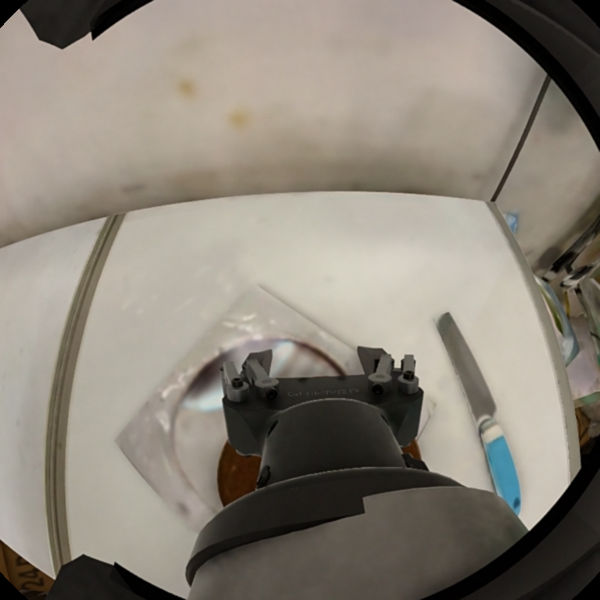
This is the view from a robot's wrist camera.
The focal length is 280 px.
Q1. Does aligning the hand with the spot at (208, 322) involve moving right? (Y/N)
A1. N

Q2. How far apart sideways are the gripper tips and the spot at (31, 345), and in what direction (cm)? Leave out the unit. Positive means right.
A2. -37.7

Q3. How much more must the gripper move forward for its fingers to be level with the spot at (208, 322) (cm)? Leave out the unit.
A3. 3.1

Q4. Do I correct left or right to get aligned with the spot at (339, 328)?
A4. right

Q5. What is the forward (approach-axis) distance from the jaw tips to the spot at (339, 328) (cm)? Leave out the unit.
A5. 2.5

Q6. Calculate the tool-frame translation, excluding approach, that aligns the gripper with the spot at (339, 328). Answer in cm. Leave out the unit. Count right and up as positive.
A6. 2.4, 1.2

